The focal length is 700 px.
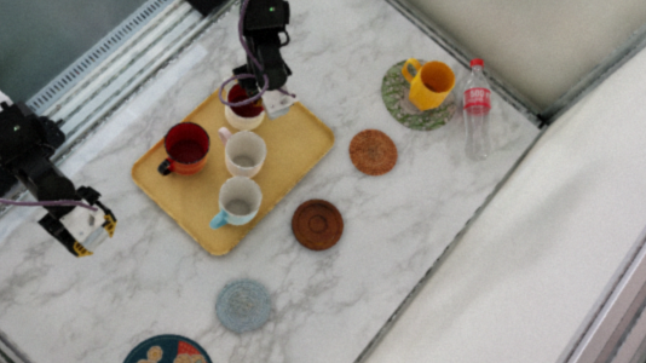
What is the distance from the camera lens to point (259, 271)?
55.97 inches

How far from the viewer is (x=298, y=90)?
1.570m

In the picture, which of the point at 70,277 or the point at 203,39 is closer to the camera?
the point at 70,277

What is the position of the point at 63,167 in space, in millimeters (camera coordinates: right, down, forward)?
(-527, -28, 1416)

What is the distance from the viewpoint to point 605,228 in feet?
2.377

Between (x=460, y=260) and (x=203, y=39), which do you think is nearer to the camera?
(x=460, y=260)

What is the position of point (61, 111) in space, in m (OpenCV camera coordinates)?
(-0.546, -0.145, 1.452)

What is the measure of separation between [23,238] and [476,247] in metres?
0.865

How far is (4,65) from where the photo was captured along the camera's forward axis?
1462 mm

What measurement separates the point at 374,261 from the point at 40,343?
0.670 metres

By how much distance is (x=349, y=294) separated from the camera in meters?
1.441

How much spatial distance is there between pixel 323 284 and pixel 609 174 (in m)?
0.701

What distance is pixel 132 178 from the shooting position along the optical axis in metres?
1.416

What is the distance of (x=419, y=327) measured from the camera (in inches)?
47.03

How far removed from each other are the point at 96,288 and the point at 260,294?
12.55 inches

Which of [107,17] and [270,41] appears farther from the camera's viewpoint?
[107,17]

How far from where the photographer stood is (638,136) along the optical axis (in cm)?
88.8
